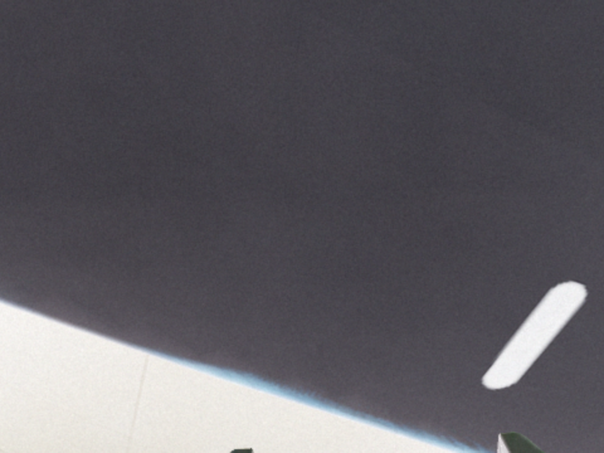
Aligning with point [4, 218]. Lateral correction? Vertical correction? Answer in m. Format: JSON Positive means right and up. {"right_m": -0.079, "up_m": 0.005}
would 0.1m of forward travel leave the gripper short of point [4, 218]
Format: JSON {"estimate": false}
